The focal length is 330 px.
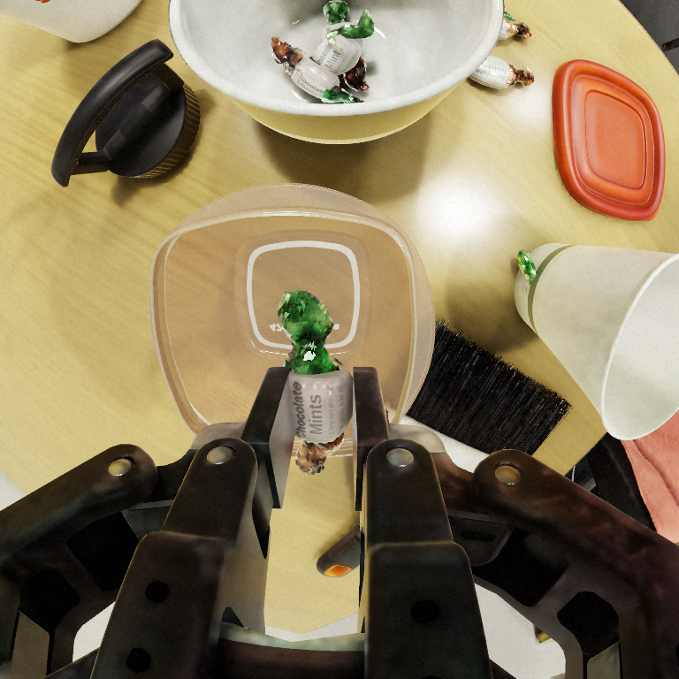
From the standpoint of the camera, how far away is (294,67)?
4.80 inches

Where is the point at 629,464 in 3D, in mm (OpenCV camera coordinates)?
(482, 208, 374)

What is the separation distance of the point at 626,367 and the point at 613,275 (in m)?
0.08

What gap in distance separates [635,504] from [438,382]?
0.46 m

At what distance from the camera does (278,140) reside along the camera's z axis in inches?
6.41

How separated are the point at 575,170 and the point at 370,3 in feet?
0.51

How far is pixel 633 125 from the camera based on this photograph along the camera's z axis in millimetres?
134

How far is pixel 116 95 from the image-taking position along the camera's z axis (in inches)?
3.87

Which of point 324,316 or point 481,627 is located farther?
point 324,316

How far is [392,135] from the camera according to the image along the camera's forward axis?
16.1 cm

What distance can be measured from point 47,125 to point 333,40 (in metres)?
0.23

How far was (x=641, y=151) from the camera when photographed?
141 mm

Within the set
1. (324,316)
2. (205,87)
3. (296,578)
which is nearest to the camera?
(324,316)

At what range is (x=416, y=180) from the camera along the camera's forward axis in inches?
6.71

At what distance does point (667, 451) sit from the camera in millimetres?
322

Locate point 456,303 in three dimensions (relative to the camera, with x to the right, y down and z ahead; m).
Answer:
(0.073, -0.022, 0.198)

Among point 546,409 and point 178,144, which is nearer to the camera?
point 178,144
